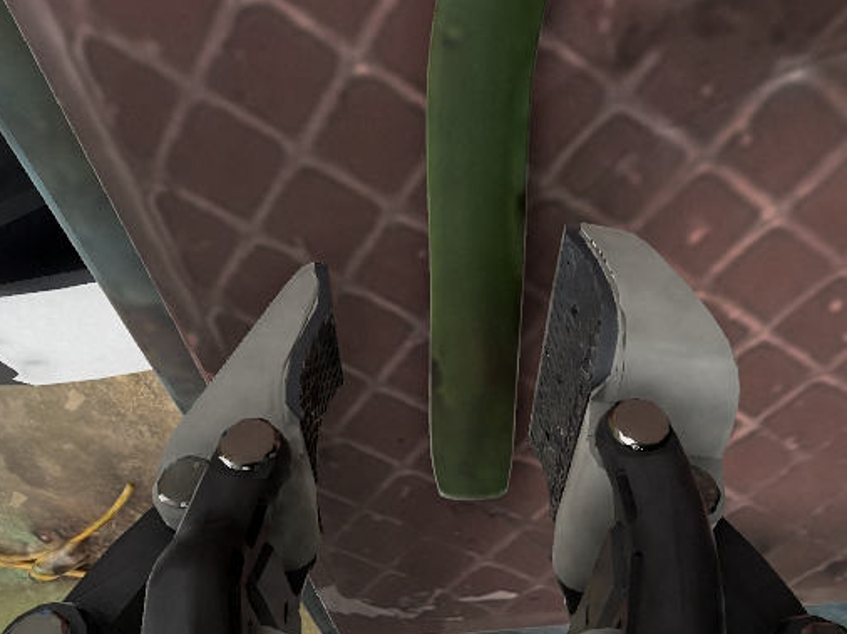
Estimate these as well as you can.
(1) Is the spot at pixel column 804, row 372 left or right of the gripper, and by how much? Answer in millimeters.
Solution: Looks like 93 mm right.
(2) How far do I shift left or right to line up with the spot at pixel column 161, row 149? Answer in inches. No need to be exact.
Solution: Should be 2 in left.
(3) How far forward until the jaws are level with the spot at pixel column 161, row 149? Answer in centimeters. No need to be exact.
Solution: About 2 cm, forward only.
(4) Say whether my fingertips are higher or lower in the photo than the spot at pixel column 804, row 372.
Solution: The fingertips are higher in the photo.
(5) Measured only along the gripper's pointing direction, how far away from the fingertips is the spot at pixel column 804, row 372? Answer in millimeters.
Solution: 6 mm from the fingertips.
